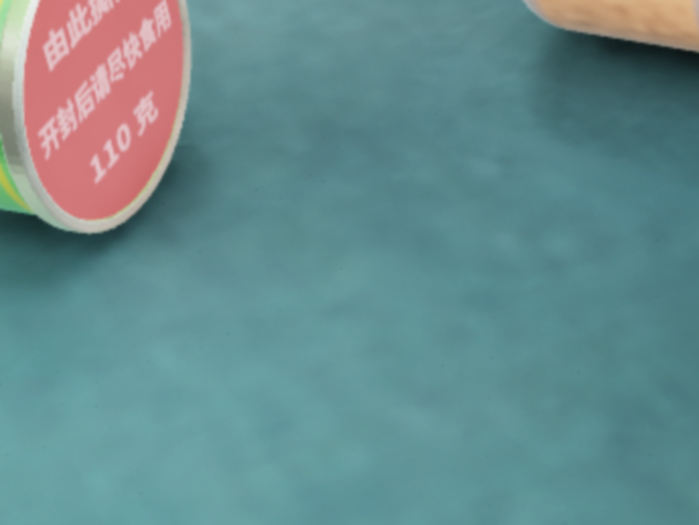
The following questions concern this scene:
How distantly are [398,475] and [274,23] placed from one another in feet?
0.595

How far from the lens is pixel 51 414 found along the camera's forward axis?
1.217 ft

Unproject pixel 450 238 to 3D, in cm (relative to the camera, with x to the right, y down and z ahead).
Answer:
(2.3, -0.5, 39.8)

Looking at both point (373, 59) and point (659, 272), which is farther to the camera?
point (373, 59)

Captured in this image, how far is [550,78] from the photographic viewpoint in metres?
0.443

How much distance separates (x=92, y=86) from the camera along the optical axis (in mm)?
398

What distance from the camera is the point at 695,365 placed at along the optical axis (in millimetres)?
354

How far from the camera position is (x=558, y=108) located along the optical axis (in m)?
0.432

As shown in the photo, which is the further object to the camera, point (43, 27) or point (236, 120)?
point (236, 120)

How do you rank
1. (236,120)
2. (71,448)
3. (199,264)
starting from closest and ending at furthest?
(71,448) < (199,264) < (236,120)

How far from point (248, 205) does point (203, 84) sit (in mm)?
59

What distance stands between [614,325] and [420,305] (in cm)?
4.2

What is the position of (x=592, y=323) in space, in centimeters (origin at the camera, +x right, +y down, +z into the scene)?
(5.0, 1.2, 36.8)

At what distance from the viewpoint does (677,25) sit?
0.412m

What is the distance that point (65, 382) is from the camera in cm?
37.9

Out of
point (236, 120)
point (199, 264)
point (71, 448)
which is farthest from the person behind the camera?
point (236, 120)

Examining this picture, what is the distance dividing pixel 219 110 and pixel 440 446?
14.1 cm

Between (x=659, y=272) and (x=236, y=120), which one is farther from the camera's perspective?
(x=236, y=120)

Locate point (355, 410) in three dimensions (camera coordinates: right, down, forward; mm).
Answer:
(1, 30, 358)

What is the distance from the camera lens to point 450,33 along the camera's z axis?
46.7 centimetres

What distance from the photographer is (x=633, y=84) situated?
0.435m

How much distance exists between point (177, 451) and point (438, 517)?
57 millimetres
